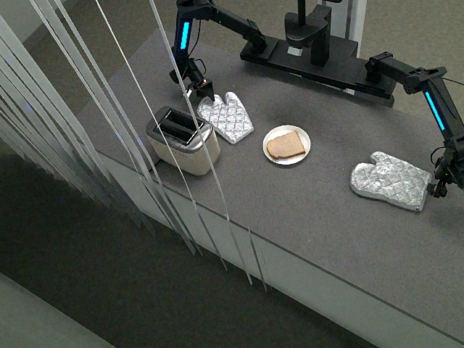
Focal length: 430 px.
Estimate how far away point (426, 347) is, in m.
1.575
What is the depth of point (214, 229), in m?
1.910
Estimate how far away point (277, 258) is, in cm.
172.8
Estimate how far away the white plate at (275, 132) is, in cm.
169.3
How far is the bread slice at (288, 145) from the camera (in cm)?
172.0
